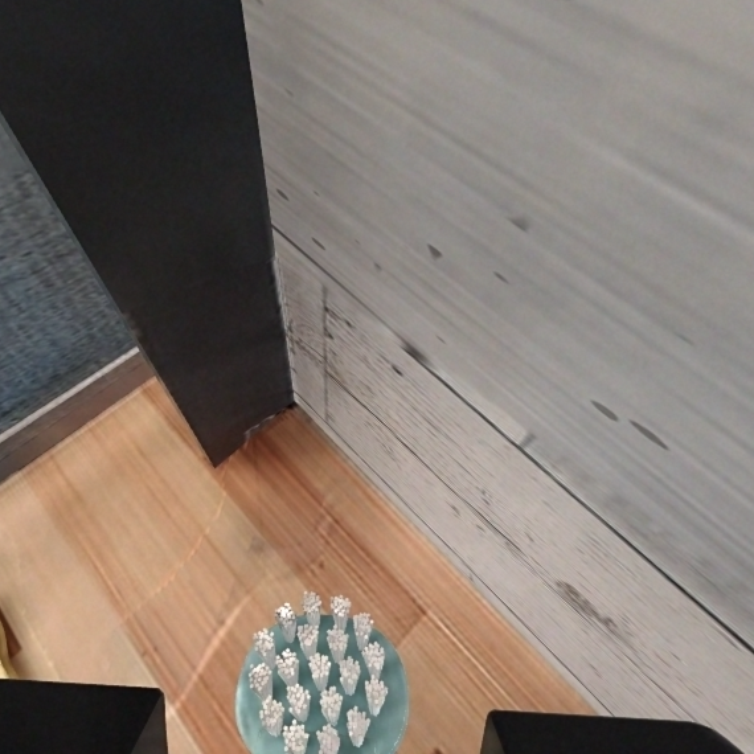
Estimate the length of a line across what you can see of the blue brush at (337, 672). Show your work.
Real size ≈ 4.1 cm
Endpoints: (240, 672), (405, 672)
Apparent size = 405 − 240 = 165 px
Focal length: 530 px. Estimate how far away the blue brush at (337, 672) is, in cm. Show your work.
Depth = focal length × real size / apparent size = 530 × 4.1 / 165 = 13.2 cm
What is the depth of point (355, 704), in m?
0.126
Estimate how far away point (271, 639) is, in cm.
12.6
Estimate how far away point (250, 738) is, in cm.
12.1
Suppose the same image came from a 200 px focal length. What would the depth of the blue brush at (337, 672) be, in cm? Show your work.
Depth = focal length × real size / apparent size = 200 × 4.1 / 165 = 5.0 cm
